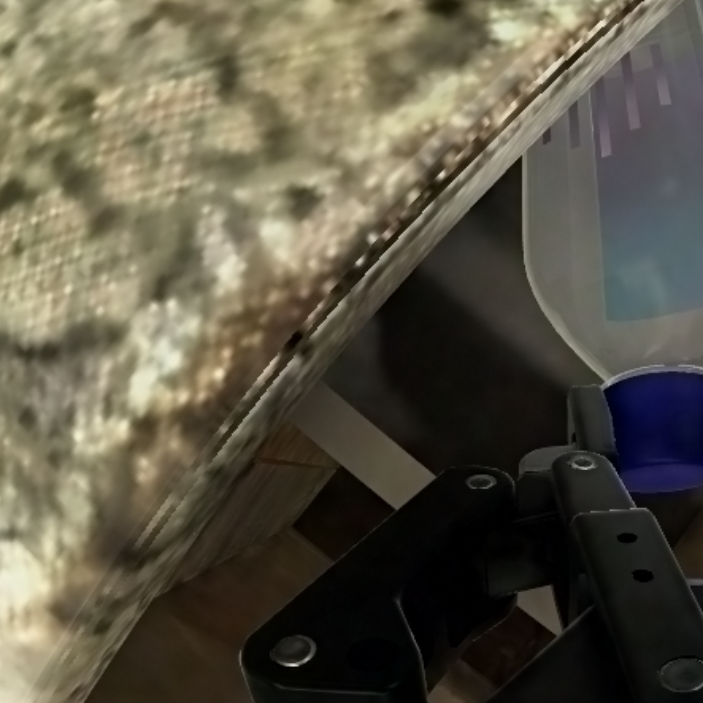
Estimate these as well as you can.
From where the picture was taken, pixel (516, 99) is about 11.1 cm away.
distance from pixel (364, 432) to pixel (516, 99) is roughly 8.5 cm
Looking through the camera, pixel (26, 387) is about 10.4 cm away.
